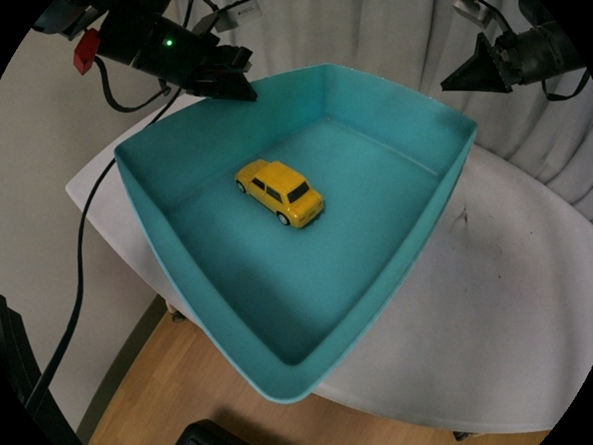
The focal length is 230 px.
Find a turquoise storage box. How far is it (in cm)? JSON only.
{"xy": [319, 269], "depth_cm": 20.3}
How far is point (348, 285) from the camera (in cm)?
19.3
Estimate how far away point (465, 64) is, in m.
0.137
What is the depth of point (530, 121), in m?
0.250
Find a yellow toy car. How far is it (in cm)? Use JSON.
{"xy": [288, 189], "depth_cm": 21.2}
